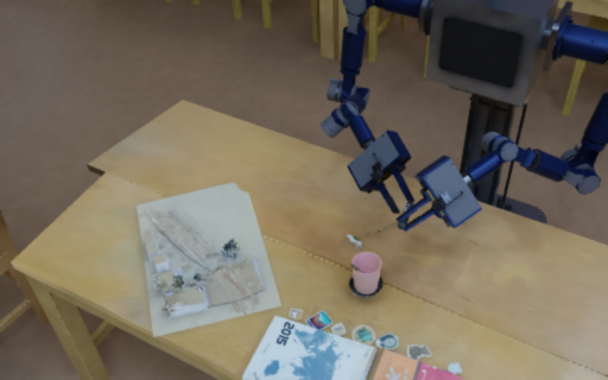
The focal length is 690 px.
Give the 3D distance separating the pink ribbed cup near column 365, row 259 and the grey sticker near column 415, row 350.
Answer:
Approx. 0.27 m
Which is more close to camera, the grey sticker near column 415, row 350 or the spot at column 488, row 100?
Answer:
The grey sticker near column 415, row 350
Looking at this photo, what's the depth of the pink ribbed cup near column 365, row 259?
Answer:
Approx. 1.89 m
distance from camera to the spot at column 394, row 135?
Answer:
Approx. 1.77 m
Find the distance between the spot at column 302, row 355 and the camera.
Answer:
Approx. 1.76 m
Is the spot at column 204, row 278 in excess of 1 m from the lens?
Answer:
Yes
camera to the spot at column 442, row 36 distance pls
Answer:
Approx. 1.85 m
